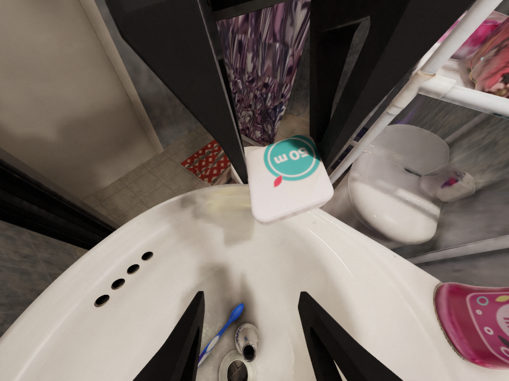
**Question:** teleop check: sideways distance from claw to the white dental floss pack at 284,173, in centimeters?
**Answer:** Roughly 1.6 cm to the right.

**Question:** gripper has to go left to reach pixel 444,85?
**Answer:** nope

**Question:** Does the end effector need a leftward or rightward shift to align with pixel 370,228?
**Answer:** Pretty sure it's right.

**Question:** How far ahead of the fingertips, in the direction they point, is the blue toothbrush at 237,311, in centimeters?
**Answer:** 12.9 cm or so.

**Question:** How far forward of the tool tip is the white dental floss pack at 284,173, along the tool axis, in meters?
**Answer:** About 0.015 m.

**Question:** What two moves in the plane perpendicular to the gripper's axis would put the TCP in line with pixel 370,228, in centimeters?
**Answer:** Move the gripper 31.5 cm to the right and 13.1 cm down.

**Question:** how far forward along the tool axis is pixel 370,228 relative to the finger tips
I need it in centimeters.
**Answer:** 26.7 cm.

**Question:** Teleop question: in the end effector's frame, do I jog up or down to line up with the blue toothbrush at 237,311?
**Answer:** Go down.

